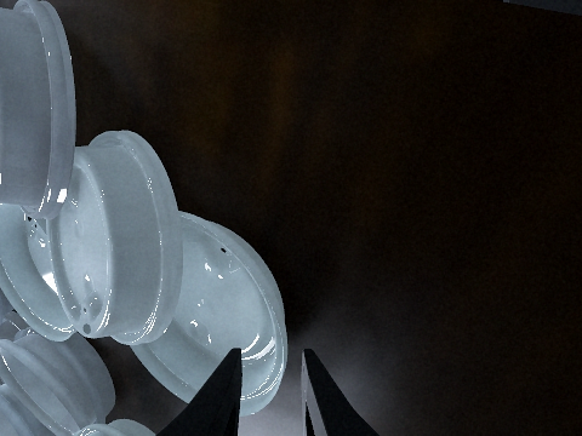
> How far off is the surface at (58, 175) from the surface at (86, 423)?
6.4 inches.
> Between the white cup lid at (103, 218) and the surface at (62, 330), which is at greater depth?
The surface at (62, 330).
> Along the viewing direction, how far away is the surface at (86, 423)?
7.3 inches.
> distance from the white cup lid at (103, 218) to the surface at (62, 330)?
5.5 inches.
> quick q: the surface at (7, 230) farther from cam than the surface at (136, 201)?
Yes.
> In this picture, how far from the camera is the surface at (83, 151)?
4.2 inches.
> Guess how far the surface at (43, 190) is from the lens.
4.7 inches.
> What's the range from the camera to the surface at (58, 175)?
4.4 inches.
